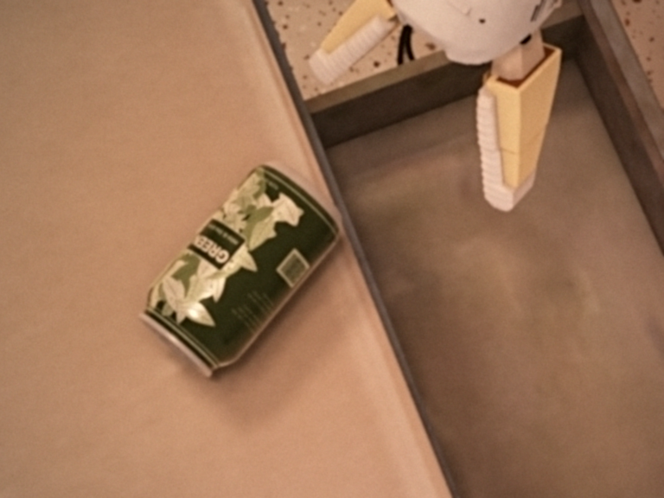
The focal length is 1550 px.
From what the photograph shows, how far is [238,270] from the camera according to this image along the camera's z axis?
87.9 centimetres

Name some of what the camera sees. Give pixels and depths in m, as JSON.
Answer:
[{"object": "green can", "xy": [222, 265], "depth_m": 0.879}]

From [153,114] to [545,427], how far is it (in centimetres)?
54.4

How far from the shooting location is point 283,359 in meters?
0.930

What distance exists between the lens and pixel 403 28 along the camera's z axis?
6.235ft

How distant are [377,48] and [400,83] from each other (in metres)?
0.556

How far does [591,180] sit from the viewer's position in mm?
1426

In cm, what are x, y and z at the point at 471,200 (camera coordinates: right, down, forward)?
(12.8, -4.5, 142.8)

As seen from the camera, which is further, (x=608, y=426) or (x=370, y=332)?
(x=608, y=426)

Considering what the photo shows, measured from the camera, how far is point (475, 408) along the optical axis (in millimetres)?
1373

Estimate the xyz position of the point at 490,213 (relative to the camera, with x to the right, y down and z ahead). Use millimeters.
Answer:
(145, -33, 1423)

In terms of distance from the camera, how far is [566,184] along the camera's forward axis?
1.426 metres

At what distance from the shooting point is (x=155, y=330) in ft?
3.025

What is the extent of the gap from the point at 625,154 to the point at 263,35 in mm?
518

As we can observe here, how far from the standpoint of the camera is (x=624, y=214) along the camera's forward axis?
141.5 centimetres

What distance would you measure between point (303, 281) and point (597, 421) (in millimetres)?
507

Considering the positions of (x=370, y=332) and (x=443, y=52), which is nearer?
(x=370, y=332)

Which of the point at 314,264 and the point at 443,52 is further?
the point at 443,52
